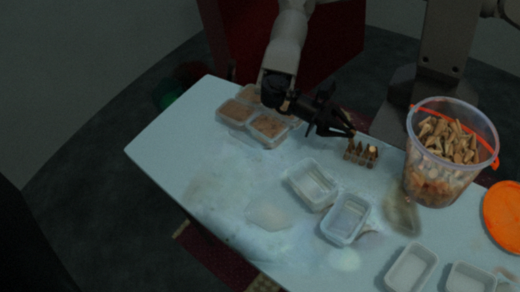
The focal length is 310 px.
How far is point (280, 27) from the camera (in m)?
0.817
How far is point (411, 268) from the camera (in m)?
0.570
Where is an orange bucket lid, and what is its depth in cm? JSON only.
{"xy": [509, 201], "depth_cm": 63.2}
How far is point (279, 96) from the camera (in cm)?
72.3
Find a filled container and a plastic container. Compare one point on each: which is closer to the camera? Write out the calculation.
Filled container: at (232, 111), depth ≈ 87.8 cm
Plastic container: at (479, 282), depth ≈ 53.9 cm
Depths: 53.9 < 87.8
Answer: plastic container
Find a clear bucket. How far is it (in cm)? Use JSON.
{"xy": [436, 185], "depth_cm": 58.7}
